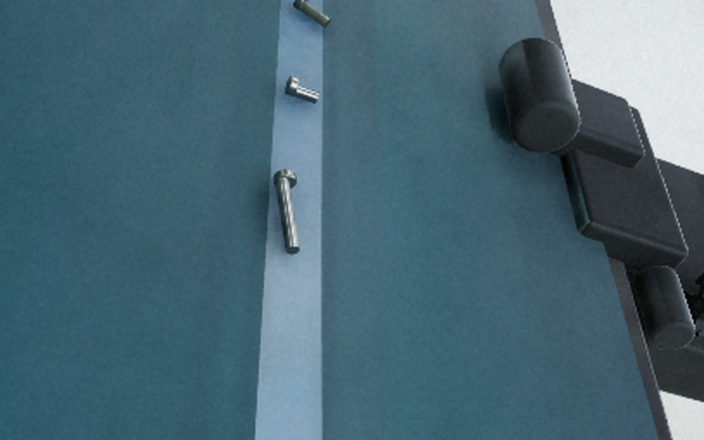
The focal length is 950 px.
What is the distance between the camera and the screw at (289, 235)? Reply in plain English.
The estimated depth of the screw at (289, 235) from the camera is 26.7 centimeters.
Point (649, 211) — depth? Reply in plain English.
Measured from the camera, point (649, 211) is 34.9 centimeters away.
Answer this for the image: point (513, 183) closer to the camera than point (489, 61)? Return a boolean.
true
Would point (520, 390) be farther from the viewpoint than point (247, 66)? Return a boolean.
false
Estimate depth: point (161, 428). Reply in plain English.
In this image, the depth of point (161, 428) is roughly 21.5 centimeters.
Point (64, 290) is how far from the camera? Reply in plain English.
Seen from the camera, point (64, 290) lies at a depth of 23.0 centimeters.
I need the actual distance from the screw at (289, 235) to point (161, 428), not the on-screen one. Reply in plain English.
In the real scene, the screw at (289, 235) and point (161, 428) are separated by 7.2 centimeters, point to point.
